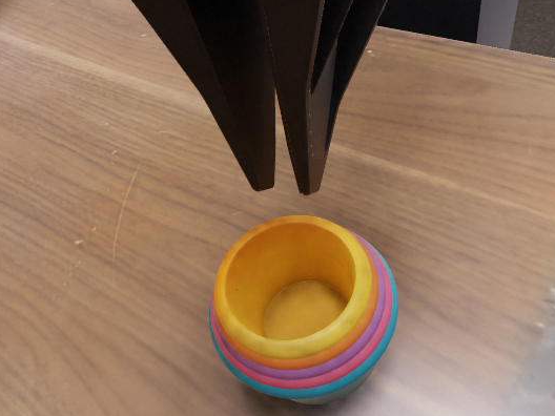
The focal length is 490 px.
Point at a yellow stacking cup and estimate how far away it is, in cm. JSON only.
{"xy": [323, 296], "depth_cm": 20.8}
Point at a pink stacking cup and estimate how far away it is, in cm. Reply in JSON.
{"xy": [356, 360], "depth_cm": 16.5}
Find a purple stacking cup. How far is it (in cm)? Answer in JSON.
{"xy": [280, 375], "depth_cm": 16.5}
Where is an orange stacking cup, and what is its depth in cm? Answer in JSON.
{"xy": [336, 348], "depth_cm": 16.0}
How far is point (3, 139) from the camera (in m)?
0.379
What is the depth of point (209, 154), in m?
0.311
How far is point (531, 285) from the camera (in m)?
0.214
